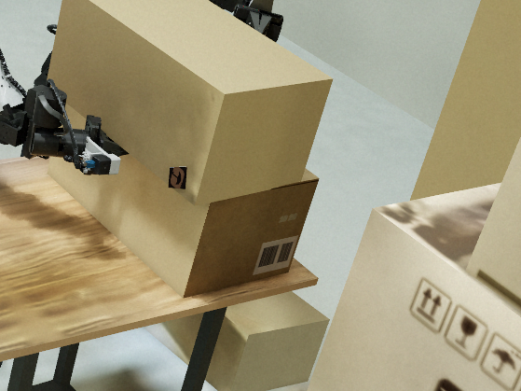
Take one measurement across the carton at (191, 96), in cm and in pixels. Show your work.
Physical size ≈ 56.5 cm
Opposite edges: (59, 14), (304, 167)
Apparent size = √((304 − 59)² + (167 − 14)²) = 289 px
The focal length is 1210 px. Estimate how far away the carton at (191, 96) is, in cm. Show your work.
Distance from the camera = focal length × physical size / apparent size = 1210 × 56.5 / 289 = 236.6 cm
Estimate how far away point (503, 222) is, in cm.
171.6
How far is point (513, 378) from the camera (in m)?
1.722
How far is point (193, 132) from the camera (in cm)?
214.1
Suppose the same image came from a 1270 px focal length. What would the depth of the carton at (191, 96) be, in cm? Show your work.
Distance from the camera = focal length × physical size / apparent size = 1270 × 56.5 / 289 = 248.3 cm
